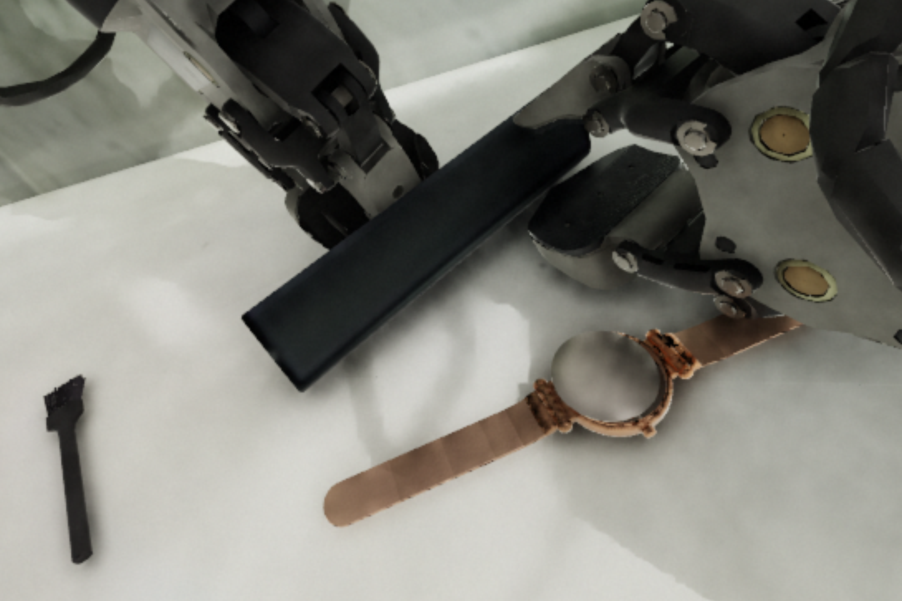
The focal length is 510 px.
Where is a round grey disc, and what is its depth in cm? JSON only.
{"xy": [624, 371], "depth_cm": 14.9}
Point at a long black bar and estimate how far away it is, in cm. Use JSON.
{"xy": [485, 179], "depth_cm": 18.7}
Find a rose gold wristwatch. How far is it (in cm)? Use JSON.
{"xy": [684, 360], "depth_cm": 15.0}
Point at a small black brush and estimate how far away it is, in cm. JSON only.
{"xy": [60, 414], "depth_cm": 19.8}
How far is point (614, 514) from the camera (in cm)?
13.3
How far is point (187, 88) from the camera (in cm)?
32.2
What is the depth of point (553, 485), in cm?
14.2
